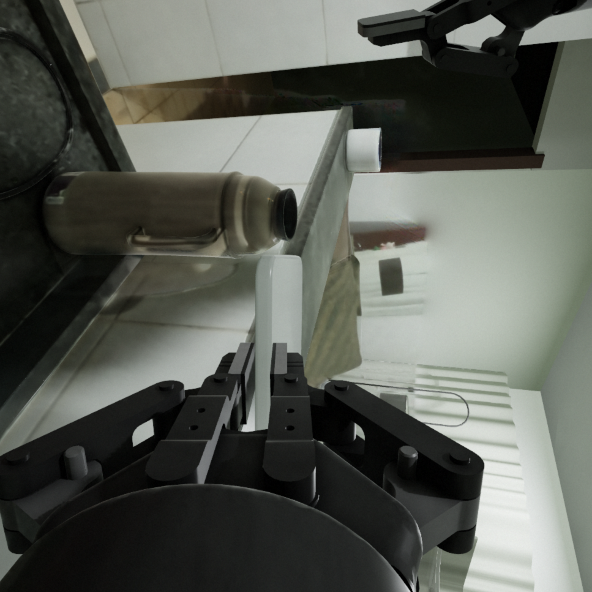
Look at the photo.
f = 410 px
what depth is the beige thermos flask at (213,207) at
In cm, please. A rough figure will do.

43

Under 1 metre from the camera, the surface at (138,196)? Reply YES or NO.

YES

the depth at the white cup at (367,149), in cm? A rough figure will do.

78

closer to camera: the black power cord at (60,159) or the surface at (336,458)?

surface at (336,458)

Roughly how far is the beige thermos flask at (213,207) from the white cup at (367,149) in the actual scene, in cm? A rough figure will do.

46

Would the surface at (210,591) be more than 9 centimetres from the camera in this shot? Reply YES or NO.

NO

